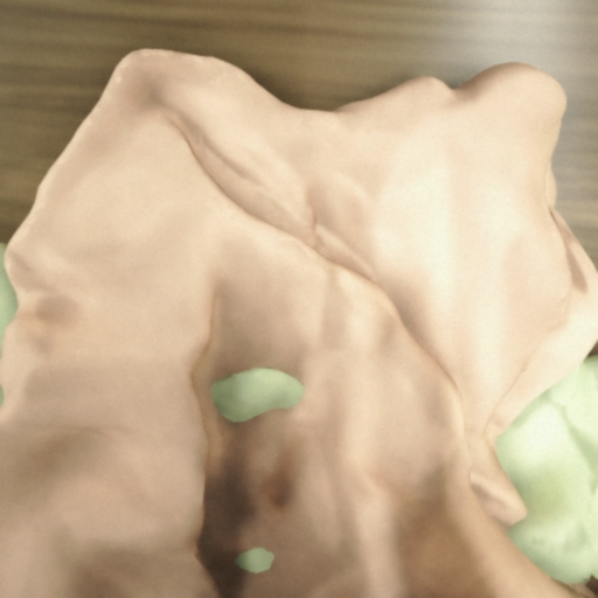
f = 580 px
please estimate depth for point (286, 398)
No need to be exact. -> 15 cm.
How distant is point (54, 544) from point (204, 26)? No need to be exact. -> 17 cm.
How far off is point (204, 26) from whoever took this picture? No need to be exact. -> 20 cm.
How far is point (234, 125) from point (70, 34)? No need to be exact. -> 8 cm.
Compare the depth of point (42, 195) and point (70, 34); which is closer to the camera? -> Point (42, 195).
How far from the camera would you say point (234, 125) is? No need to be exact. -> 18 cm.
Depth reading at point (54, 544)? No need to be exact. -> 13 cm.
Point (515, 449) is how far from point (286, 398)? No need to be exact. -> 8 cm.
